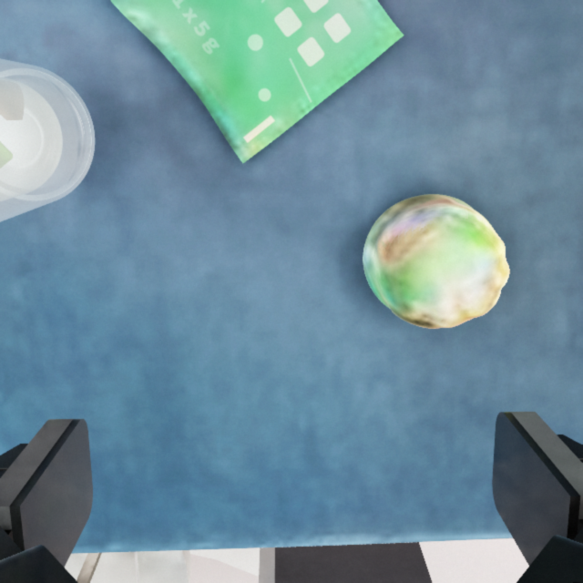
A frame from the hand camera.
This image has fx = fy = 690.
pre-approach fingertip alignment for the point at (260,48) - left: 1 cm / up: 10 cm
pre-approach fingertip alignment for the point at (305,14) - right: 1 cm / up: 12 cm
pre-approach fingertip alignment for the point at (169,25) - left: 5 cm / up: 11 cm
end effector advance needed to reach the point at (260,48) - 18 cm
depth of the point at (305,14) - 30 cm
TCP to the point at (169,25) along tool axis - 18 cm
